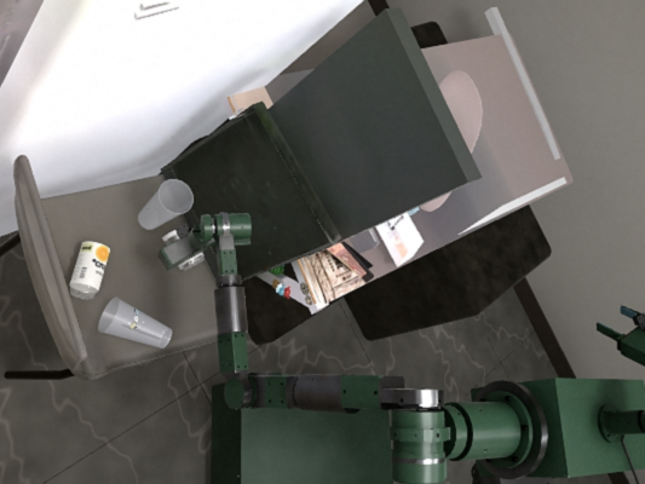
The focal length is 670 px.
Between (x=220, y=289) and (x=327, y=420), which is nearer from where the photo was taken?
(x=220, y=289)

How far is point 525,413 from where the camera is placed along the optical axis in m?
1.109

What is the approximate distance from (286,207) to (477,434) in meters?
0.662

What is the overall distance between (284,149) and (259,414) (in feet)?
2.633

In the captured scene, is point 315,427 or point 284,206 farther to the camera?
point 315,427

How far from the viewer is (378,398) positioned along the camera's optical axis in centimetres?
107.1

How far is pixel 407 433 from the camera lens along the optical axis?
100.7 centimetres

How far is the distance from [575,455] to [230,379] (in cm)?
63.8

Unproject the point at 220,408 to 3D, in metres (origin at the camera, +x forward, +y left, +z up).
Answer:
(1.909, 0.289, -0.474)

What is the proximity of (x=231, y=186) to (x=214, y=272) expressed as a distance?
24.4cm

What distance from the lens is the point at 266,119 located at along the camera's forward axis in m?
1.382

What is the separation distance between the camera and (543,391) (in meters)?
1.137

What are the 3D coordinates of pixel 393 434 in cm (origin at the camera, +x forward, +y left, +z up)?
(102.4, -11.0, -29.8)

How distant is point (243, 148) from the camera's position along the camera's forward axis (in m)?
1.477

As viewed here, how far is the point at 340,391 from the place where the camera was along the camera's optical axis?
3.699ft

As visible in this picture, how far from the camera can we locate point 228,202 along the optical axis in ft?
5.186

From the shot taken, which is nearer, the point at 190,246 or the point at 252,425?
the point at 190,246
